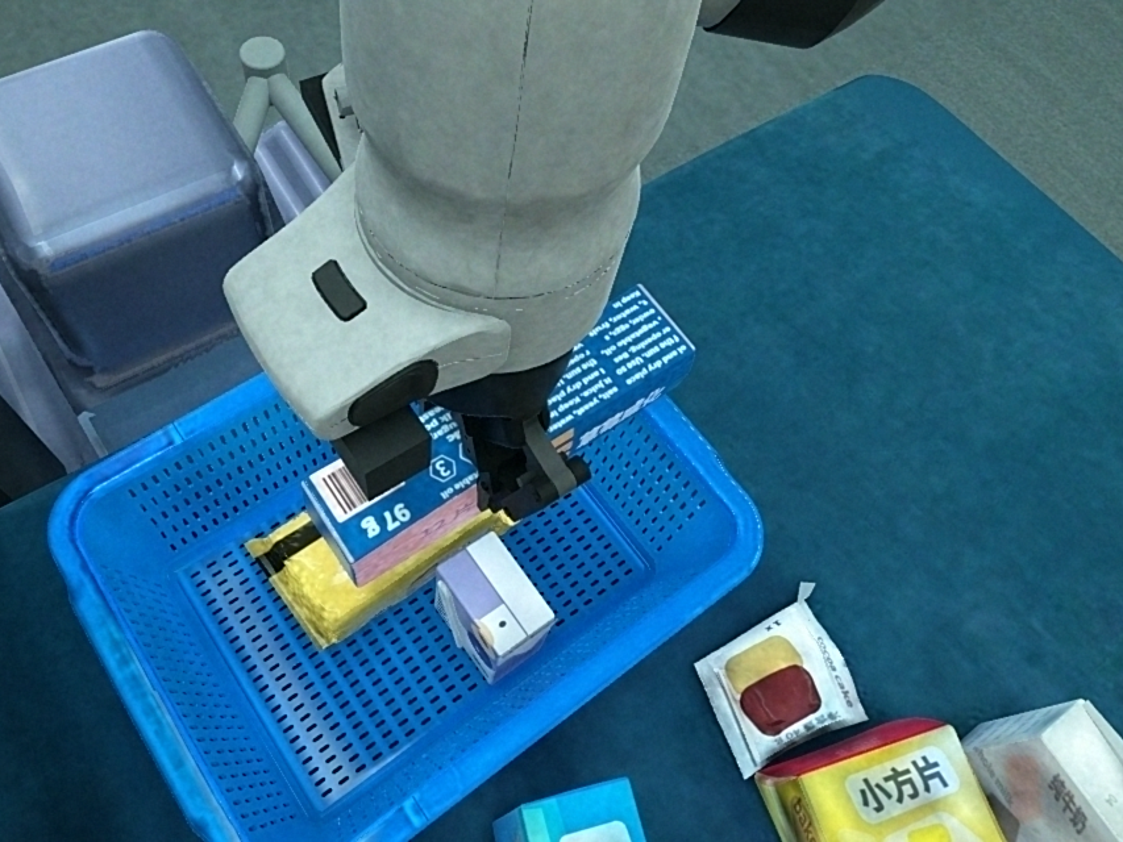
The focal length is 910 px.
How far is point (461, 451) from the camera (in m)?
0.447
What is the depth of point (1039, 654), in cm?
62.3
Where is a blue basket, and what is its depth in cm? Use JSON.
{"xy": [128, 546], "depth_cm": 56.1}
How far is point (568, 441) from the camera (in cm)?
47.1
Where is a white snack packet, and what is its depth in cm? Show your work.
Pixel: (805, 678)
Endpoints: (713, 707), (839, 651)
Apparent size = sqrt((839 - 713)^2 + (707 - 651)^2) = 138 px
Actual size: about 9.3 cm
Distance from the camera = focal length * actual size / apparent size = 910 * 9.3 / 138 = 61.3 cm
